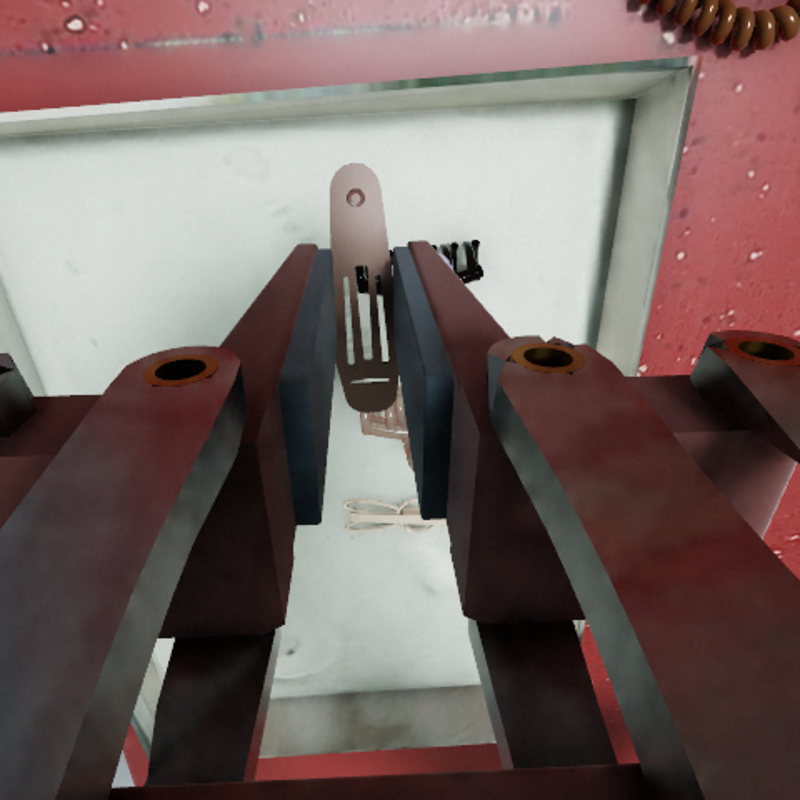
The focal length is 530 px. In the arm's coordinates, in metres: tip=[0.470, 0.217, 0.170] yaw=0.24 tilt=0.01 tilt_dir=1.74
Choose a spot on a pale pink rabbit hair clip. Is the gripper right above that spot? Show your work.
Pale pink rabbit hair clip: pixel (402, 519)
Going straight down, the gripper lands at: (362, 226)
Error right in the picture ≈ 0.013 m
Error up in the picture ≈ -0.122 m
Picture right, in the arm's axes = (cos(yaw), sin(yaw)) = (cos(0.24), sin(0.24)) = (0.971, 0.238)
Picture up, in the arm's axes = (-sin(yaw), cos(yaw)) = (-0.238, 0.971)
Move = error right · picture right + error up · picture up = 0.013 · (0.971, 0.238) + (-0.122) · (-0.238, 0.971) = (0.042, -0.115) m
New position = tip + move = (0.470, 0.217) + (0.042, -0.115) = (0.512, 0.102) m
Length of the move = √(0.042² + (-0.115)²) = 0.122 m
Lined up (within 0.02 m)? 0.122 ≥ 0.02, so no
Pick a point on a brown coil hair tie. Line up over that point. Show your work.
Brown coil hair tie: pixel (729, 9)
Going straight down, the gripper lands at: (362, 226)
Error right in the picture ≈ 0.101 m
Error up in the picture ≈ 0.057 m
Picture right, in the arm's axes = (cos(yaw), sin(yaw)) = (cos(0.24), sin(0.24)) = (0.971, 0.238)
Picture up, in the arm's axes = (-sin(yaw), cos(yaw)) = (-0.238, 0.971)
Move = error right · picture right + error up · picture up = 0.101 · (0.971, 0.238) + 0.057 · (-0.238, 0.971) = (0.085, 0.079) m
New position = tip + move = (0.470, 0.217) + (0.085, 0.079) = (0.555, 0.296) m
Length of the move = √(0.085² + 0.079²) = 0.116 m
Lined up before moving (within 0.02 m)? 0.116 ≥ 0.02, so no
